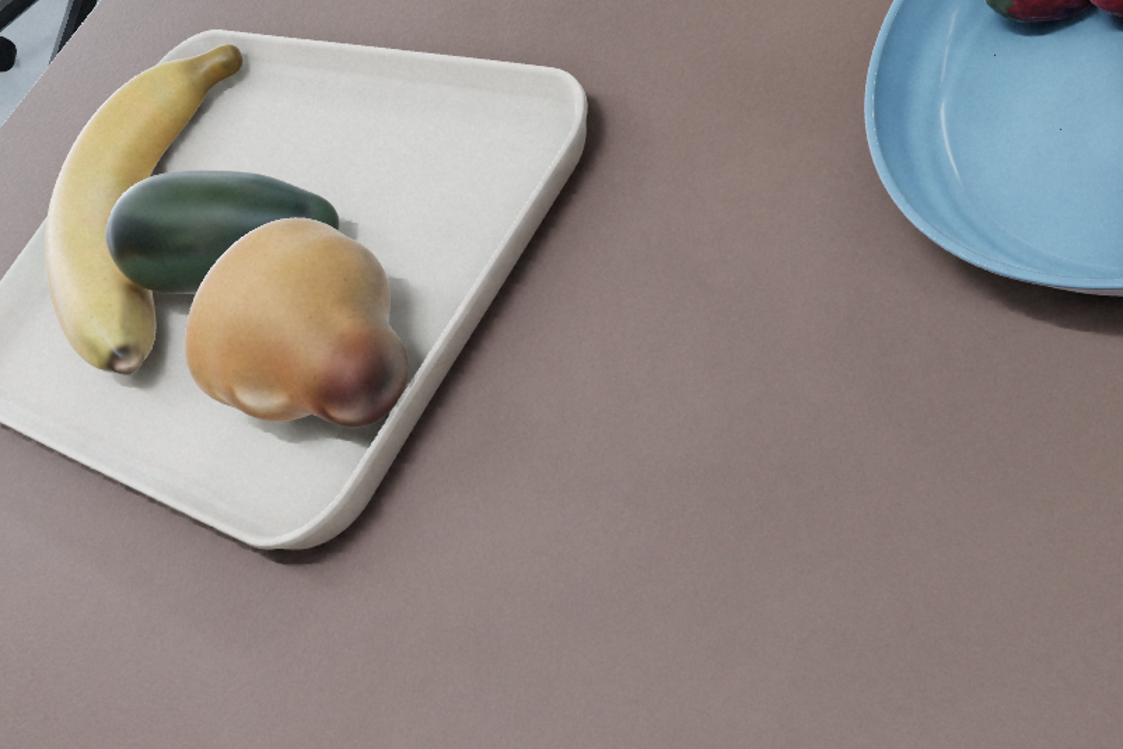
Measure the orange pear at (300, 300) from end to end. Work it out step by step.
True size ≈ 7.7 cm
Endpoints: (291, 419), (308, 218)
Size in pixels = √((308 − 291)² + (419 − 218)²) = 202 px
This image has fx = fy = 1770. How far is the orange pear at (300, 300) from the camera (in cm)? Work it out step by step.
Depth = focal length × true size / size in pixels = 1770 × 7.7 / 202 = 67.5 cm
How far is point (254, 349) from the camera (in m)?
0.64
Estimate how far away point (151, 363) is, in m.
0.77
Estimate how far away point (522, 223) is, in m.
0.66
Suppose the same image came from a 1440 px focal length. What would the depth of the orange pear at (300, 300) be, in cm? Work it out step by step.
Depth = focal length × true size / size in pixels = 1440 × 7.7 / 202 = 54.9 cm
